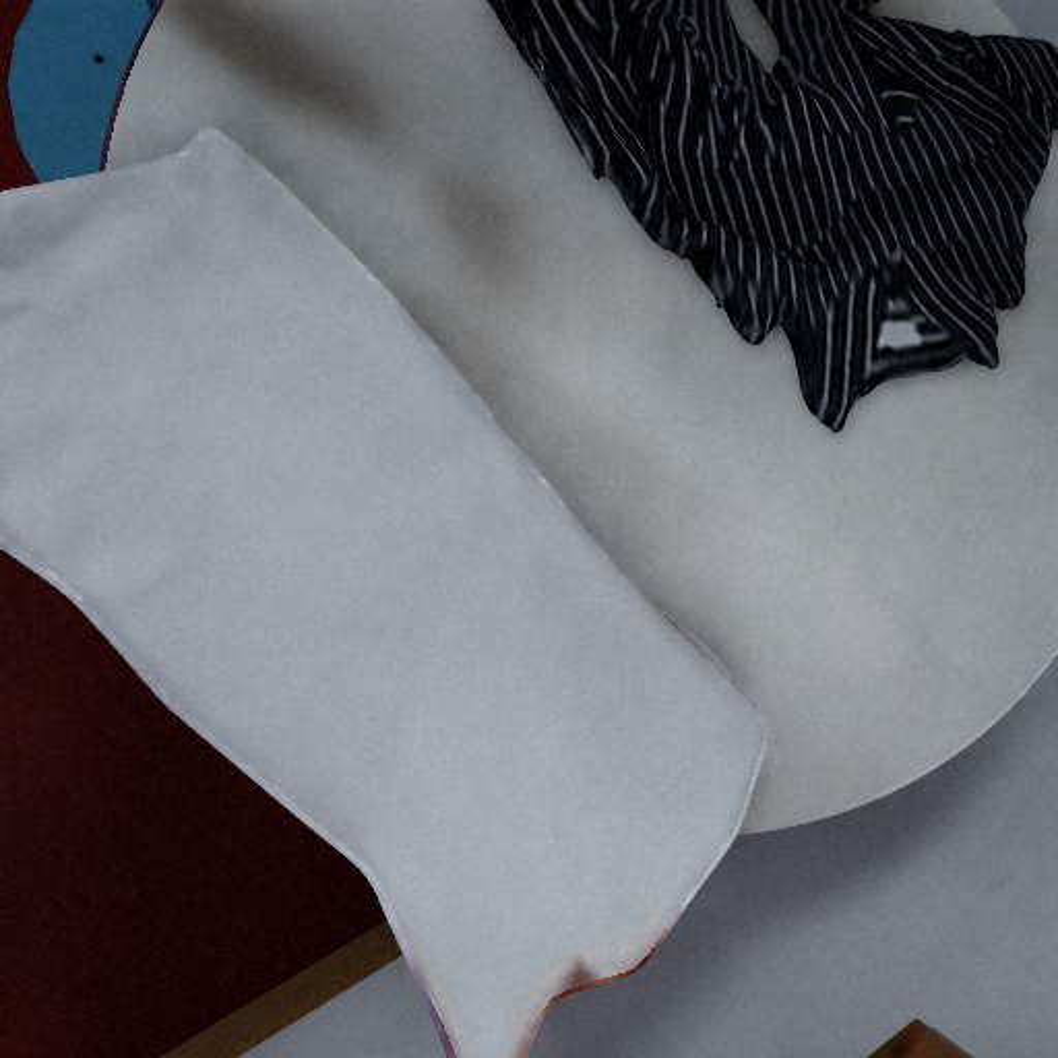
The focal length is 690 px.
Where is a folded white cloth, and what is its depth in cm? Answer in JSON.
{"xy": [335, 620], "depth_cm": 36.5}
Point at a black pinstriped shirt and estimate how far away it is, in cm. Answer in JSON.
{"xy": [873, 129], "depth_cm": 54.3}
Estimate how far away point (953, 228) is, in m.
0.547
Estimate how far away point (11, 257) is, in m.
0.337
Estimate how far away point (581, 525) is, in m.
0.400
